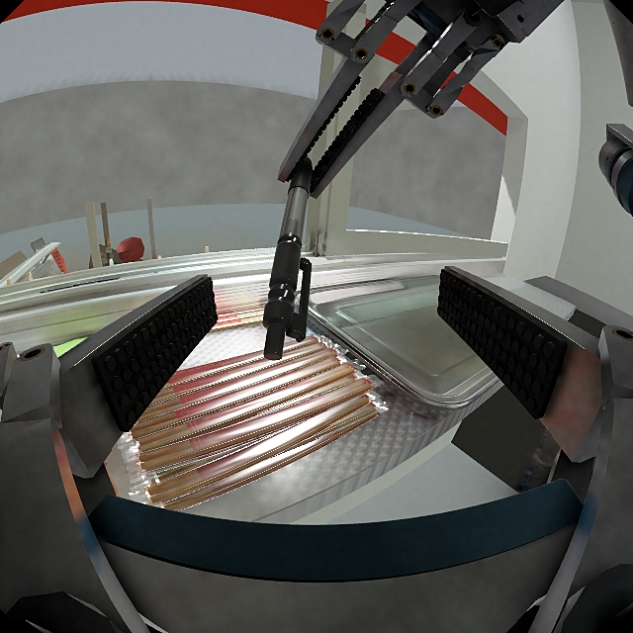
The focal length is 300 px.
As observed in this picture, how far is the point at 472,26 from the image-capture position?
78 millimetres

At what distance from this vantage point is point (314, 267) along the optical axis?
1.582 feet

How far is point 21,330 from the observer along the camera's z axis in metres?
0.244

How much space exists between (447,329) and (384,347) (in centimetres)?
13.1

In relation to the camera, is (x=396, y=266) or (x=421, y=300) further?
(x=396, y=266)

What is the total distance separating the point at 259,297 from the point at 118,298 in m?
0.201

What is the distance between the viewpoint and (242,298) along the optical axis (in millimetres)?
415

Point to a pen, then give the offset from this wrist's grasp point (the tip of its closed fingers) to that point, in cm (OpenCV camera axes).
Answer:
[279,282], offset (-1.9, 0.1, -2.0)

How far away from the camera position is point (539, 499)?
17mm

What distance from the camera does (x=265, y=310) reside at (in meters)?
0.109

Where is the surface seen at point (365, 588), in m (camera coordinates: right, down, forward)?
(0.003, 0.018, 0.014)

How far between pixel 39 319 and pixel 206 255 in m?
0.269

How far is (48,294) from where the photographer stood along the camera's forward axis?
269mm

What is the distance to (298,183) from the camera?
149 mm

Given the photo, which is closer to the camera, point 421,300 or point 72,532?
point 72,532

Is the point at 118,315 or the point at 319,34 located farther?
the point at 118,315

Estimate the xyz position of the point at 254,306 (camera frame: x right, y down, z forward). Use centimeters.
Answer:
(-9.1, -1.5, 43.1)

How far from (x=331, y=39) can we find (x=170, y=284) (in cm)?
34.8

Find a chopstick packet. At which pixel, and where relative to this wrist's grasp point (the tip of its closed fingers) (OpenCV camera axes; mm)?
(260, 376), offset (-51, 64, 105)
